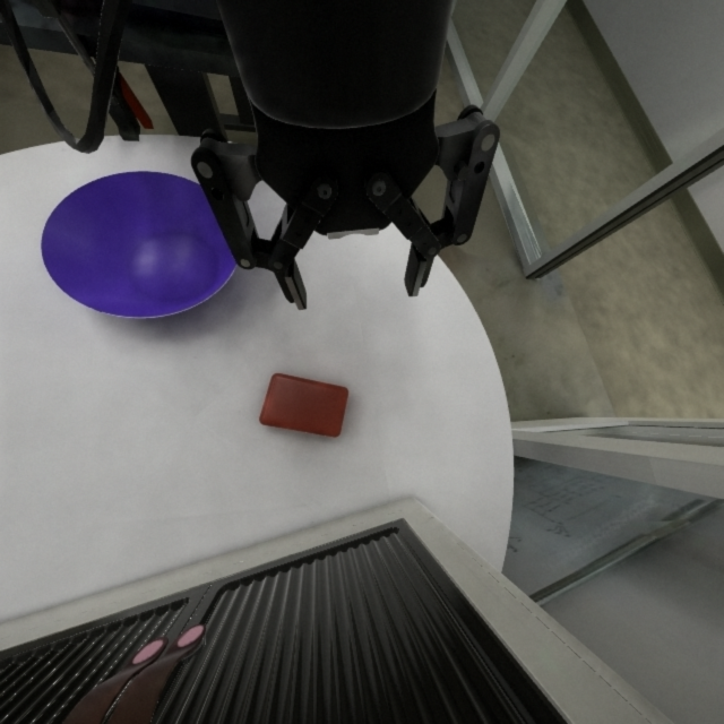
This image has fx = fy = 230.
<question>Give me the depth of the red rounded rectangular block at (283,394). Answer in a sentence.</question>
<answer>The depth of the red rounded rectangular block at (283,394) is 27.5 centimetres.</answer>
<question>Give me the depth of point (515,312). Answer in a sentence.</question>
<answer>The depth of point (515,312) is 135.7 centimetres.</answer>
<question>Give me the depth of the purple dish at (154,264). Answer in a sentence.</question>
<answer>The depth of the purple dish at (154,264) is 31.3 centimetres.</answer>
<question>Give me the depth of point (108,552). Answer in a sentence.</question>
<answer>The depth of point (108,552) is 24.0 centimetres.</answer>
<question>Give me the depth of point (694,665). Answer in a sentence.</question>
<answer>The depth of point (694,665) is 32.8 centimetres.</answer>
